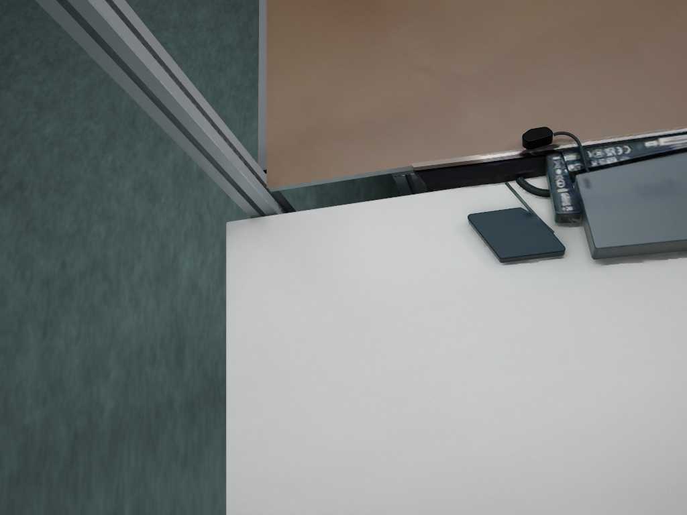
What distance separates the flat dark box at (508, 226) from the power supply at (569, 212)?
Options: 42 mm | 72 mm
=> 72 mm
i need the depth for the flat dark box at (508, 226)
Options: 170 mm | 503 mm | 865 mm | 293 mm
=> 865 mm
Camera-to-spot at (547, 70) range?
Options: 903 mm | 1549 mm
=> 903 mm
